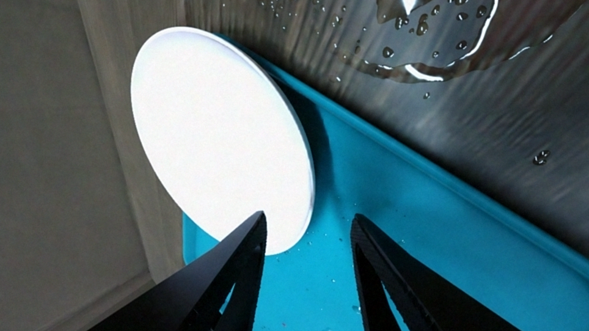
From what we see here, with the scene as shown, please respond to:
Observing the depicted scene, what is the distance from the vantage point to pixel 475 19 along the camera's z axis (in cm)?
7.5

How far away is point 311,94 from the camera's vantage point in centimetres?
10.5

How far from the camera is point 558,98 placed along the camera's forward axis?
0.069 meters

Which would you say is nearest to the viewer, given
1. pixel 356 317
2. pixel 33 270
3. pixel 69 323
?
pixel 356 317

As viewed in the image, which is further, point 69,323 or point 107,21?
point 69,323

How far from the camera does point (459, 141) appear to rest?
0.091 metres

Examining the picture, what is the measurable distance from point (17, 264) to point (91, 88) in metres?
0.395

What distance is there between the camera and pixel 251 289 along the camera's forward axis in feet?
0.257

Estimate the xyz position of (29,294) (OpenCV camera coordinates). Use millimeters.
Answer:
(-594, 289, 464)

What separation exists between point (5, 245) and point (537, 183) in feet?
2.345

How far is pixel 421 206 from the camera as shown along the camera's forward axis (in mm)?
107

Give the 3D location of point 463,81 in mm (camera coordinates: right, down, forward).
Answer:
(73, -36, 83)

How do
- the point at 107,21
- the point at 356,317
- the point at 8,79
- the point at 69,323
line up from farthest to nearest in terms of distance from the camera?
the point at 69,323
the point at 8,79
the point at 107,21
the point at 356,317

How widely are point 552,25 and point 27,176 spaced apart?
0.615 m

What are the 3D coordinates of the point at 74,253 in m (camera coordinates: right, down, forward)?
(-0.526, 0.213, 0.494)

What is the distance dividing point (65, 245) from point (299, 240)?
0.605m

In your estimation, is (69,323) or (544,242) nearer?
(544,242)

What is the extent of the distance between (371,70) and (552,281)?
0.128m

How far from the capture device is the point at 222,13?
0.146 m

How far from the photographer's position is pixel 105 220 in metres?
0.506

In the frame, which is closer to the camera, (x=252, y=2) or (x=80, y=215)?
(x=252, y=2)

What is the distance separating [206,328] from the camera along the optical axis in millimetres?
43

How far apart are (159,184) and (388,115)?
0.389 metres
